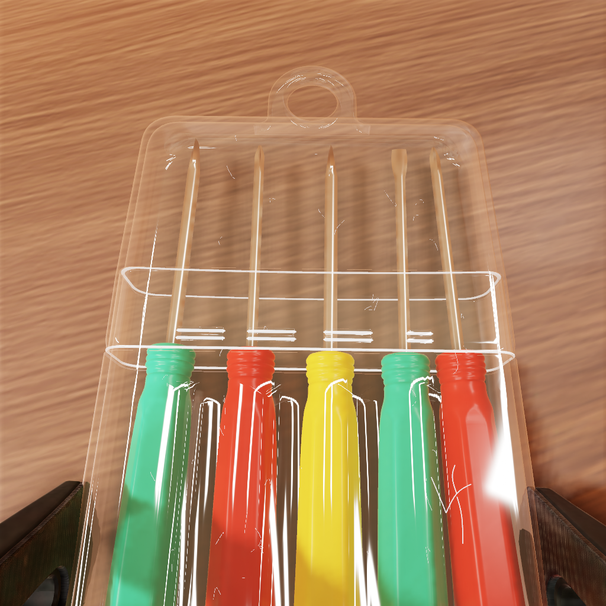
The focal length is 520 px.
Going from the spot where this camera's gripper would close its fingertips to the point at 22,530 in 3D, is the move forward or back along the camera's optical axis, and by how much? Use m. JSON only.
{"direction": "back", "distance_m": 0.021}

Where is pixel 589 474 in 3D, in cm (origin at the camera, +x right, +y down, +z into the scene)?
(5.6, 3.4, 10.3)

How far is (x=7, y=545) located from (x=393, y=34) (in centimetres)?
14.4

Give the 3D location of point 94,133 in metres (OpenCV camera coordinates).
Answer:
(-0.053, -0.043, 0.133)

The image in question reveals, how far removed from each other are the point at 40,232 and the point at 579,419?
0.125 meters

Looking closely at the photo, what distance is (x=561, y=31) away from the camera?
144mm

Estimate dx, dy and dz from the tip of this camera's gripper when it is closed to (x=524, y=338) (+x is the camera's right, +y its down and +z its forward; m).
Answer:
(0.047, -0.030, 0.019)

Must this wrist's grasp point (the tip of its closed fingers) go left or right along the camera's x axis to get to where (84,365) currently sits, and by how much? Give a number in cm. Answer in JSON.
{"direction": "left", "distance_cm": 4.7}

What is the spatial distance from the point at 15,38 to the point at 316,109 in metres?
0.086

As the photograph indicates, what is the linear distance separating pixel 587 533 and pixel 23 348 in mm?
109

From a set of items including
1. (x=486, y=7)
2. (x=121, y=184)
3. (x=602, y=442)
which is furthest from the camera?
(x=486, y=7)

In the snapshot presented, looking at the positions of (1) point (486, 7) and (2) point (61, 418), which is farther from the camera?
(1) point (486, 7)

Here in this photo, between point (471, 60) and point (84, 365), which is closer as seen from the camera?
point (84, 365)

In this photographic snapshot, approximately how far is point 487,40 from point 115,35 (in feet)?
0.334

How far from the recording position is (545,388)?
10.9 centimetres

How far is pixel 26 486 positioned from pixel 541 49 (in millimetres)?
162

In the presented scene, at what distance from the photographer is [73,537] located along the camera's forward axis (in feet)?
0.273

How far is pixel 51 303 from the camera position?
0.116 metres

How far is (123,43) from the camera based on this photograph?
5.64 inches

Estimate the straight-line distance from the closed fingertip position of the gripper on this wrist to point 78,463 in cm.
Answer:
4.7

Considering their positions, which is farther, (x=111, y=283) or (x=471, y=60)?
(x=471, y=60)

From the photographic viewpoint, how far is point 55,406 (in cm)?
10.8

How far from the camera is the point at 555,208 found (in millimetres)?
124

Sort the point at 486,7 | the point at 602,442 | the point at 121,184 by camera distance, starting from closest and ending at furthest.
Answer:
the point at 602,442 → the point at 121,184 → the point at 486,7

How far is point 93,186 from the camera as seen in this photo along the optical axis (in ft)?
0.417

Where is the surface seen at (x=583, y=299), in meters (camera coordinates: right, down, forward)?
(0.062, -0.001, 0.116)

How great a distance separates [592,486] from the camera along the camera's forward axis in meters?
0.102
